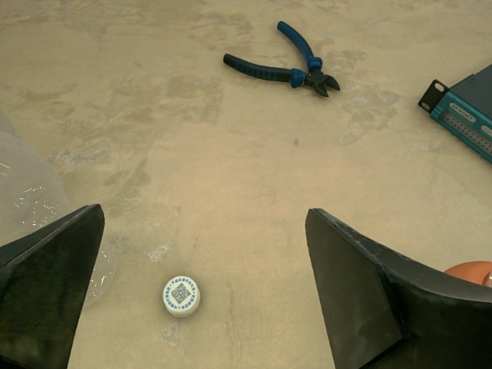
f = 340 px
the white bottle cap seen at (176, 296) separation from fingertips: 6.5 in
TCP to the spot at pixel (316, 132) along tool axis: 7.8 in
forward distance from the jaw tips along the gripper's pointing direction to the spot at pixel (271, 49): 13.7 in
the spot at pixel (171, 65) separation from fingertips: 13.8 in
the spot at pixel (316, 132) offset left or right of the gripper: right by 4.6 in
